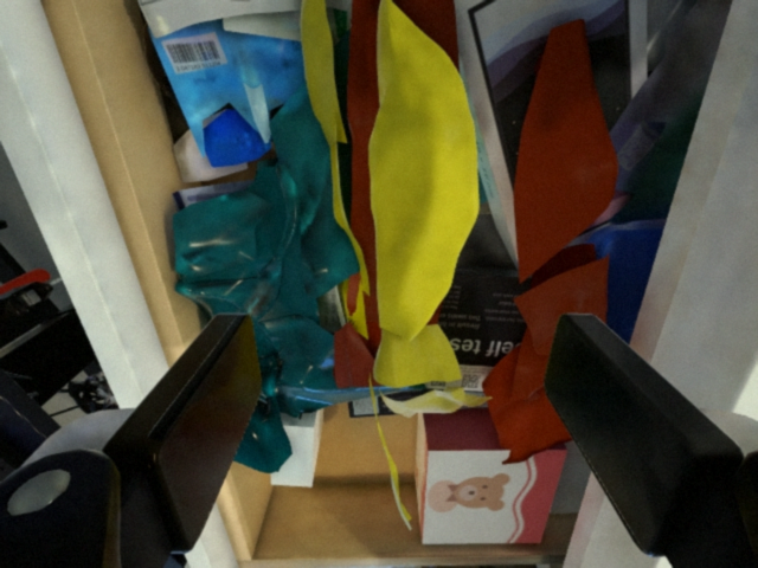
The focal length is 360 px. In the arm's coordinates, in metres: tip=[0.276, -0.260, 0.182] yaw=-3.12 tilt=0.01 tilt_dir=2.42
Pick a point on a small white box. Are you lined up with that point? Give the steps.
Small white box: at (308, 449)
Going straight down, the gripper lands at: (389, 232)
Error right in the image ≈ -0.064 m
Error up in the image ≈ -0.205 m
Image right, in the arm's axes = (cos(yaw), sin(yaw)) = (cos(-3.12), sin(-3.12)) = (-1.000, -0.022)
Image up, in the arm's axes = (-sin(yaw), cos(yaw)) = (0.022, -1.000)
Move = error right · image right + error up · image up = -0.064 · (-1.000, -0.022) + (-0.205) · (0.022, -1.000) = (0.059, 0.206) m
Target = tip + move = (0.276, -0.260) + (0.059, 0.206) = (0.335, -0.054) m
Length of the move = √(0.059² + 0.206²) = 0.214 m
Lined up (within 0.02 m)? 0.214 ≥ 0.02, so no
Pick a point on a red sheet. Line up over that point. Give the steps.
Red sheet: at (575, 195)
Going straight down, the gripper lands at: (389, 232)
Error right in the image ≈ 0.100 m
Error up in the image ≈ 0.011 m
Image right, in the arm's axes = (cos(yaw), sin(yaw)) = (cos(-3.12), sin(-3.12)) = (-1.000, -0.022)
Image up, in the arm's axes = (-sin(yaw), cos(yaw)) = (0.022, -1.000)
Move = error right · image right + error up · image up = 0.100 · (-1.000, -0.022) + 0.011 · (0.022, -1.000) = (-0.100, -0.013) m
Target = tip + move = (0.276, -0.260) + (-0.100, -0.013) = (0.176, -0.273) m
Length of the move = √((-0.100)² + (-0.013)²) = 0.101 m
Lined up to begin with (within 0.02 m)? 0.101 ≥ 0.02, so no
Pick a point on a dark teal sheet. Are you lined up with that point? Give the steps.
Dark teal sheet: at (290, 245)
Going straight down, the gripper lands at: (389, 232)
Error right in the image ≈ -0.062 m
Error up in the image ≈ -0.025 m
Image right, in the arm's axes = (cos(yaw), sin(yaw)) = (cos(-3.12), sin(-3.12)) = (-1.000, -0.022)
Image up, in the arm's axes = (-sin(yaw), cos(yaw)) = (0.022, -1.000)
Move = error right · image right + error up · image up = -0.062 · (-1.000, -0.022) + (-0.025) · (0.022, -1.000) = (0.061, 0.026) m
Target = tip + move = (0.276, -0.260) + (0.061, 0.026) = (0.337, -0.234) m
Length of the move = √(0.061² + 0.026²) = 0.066 m
Lined up (within 0.02 m)? 0.066 ≥ 0.02, so no
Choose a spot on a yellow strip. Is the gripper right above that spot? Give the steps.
Yellow strip: at (432, 199)
Going straight down, the gripper lands at: (389, 232)
Error right in the image ≈ 0.016 m
Error up in the image ≈ 0.020 m
Image right, in the arm's axes = (cos(yaw), sin(yaw)) = (cos(-3.12), sin(-3.12)) = (-1.000, -0.022)
Image up, in the arm's axes = (-sin(yaw), cos(yaw)) = (0.022, -1.000)
Move = error right · image right + error up · image up = 0.016 · (-1.000, -0.022) + 0.020 · (0.022, -1.000) = (-0.016, -0.020) m
Target = tip + move = (0.276, -0.260) + (-0.016, -0.020) = (0.260, -0.280) m
Length of the move = √((-0.016)² + (-0.020)²) = 0.026 m
Lined up (within 0.02 m)? 0.026 ≥ 0.02, so no
